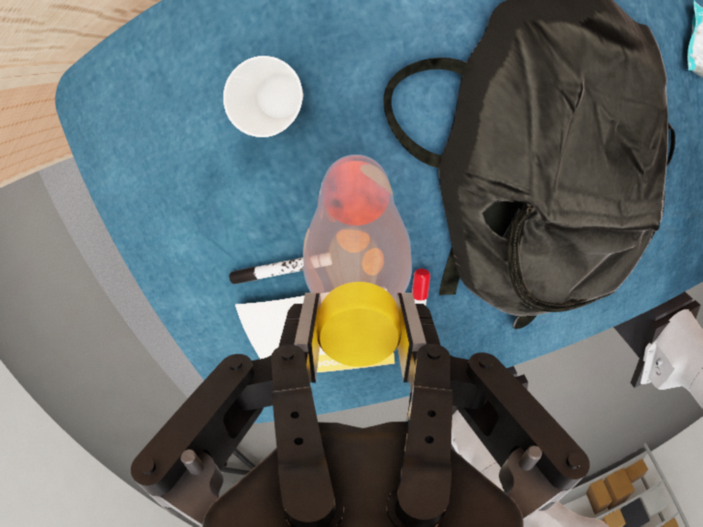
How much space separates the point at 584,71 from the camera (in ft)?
0.92

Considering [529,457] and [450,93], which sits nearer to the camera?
[529,457]

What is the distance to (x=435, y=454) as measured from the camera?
3.02 inches

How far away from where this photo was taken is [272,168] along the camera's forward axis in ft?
1.28

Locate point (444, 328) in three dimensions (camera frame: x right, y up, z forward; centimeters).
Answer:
(14.3, -10.1, 50.7)

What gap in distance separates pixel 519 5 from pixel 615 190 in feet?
0.84

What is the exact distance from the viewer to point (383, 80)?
0.34 meters

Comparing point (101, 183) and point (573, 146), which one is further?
point (101, 183)

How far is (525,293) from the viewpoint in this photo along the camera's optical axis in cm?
41.2

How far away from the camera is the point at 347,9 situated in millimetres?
303

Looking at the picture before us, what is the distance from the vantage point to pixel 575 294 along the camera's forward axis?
42.4cm

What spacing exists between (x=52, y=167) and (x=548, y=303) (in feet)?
5.69

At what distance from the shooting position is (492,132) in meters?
0.33

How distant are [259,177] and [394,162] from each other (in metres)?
0.16

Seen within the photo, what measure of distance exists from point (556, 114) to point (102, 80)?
1.815 ft

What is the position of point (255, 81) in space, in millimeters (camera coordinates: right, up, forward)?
(-101, 193, 318)

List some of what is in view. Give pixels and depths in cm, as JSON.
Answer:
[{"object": "white marker", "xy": [257, 274], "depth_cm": 43.7}, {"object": "white paper cup", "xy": [263, 91], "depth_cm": 34.0}, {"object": "clear bottle", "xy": [358, 258], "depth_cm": 15.9}, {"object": "black backpack", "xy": [534, 176], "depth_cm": 33.5}]

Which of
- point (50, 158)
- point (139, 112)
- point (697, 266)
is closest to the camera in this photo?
point (139, 112)
